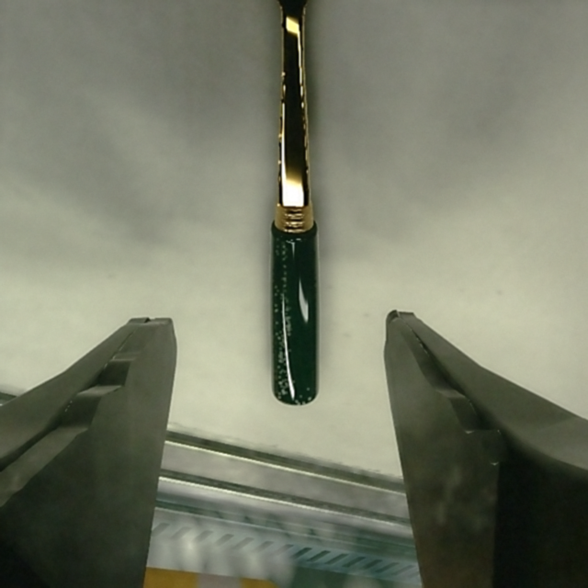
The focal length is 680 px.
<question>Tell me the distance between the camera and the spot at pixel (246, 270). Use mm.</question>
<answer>172 mm</answer>
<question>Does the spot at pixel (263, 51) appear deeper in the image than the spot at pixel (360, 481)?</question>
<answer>nope</answer>
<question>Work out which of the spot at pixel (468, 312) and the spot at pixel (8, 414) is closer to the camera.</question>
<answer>the spot at pixel (8, 414)</answer>
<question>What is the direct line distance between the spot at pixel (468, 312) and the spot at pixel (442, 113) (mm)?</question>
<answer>68 mm</answer>
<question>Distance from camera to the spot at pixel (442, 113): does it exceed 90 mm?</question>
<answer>yep</answer>
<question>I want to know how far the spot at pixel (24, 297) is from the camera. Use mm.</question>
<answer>177 mm</answer>
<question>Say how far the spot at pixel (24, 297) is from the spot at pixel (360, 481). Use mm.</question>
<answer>165 mm</answer>
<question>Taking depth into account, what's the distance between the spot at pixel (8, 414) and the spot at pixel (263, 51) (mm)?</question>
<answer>76 mm</answer>
